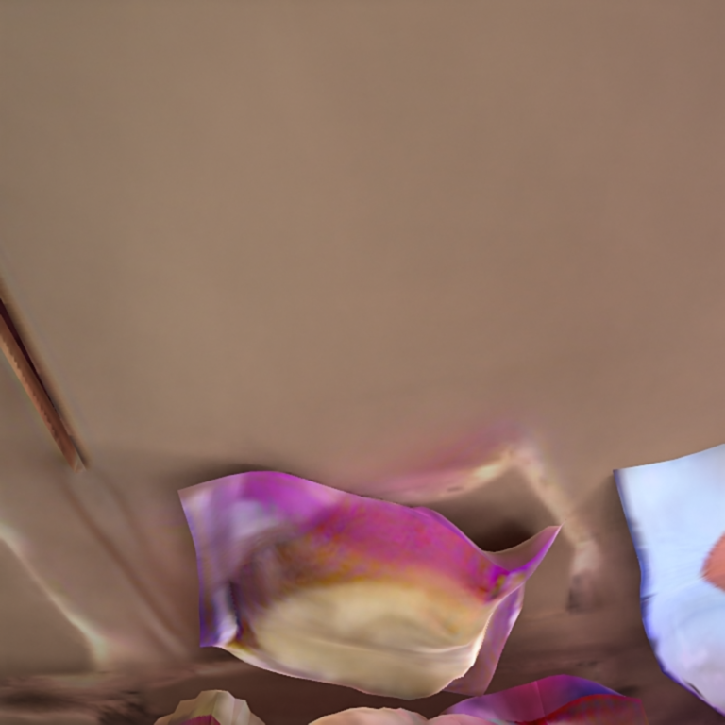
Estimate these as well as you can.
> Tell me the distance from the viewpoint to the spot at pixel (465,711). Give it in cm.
14.9 centimetres
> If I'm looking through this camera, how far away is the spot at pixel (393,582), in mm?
120 millimetres
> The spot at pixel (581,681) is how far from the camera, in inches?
6.1 inches
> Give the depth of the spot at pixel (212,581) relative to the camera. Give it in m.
0.124 metres
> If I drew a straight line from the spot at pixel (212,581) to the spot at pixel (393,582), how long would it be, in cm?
2.8 centimetres
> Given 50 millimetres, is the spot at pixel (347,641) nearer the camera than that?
nope
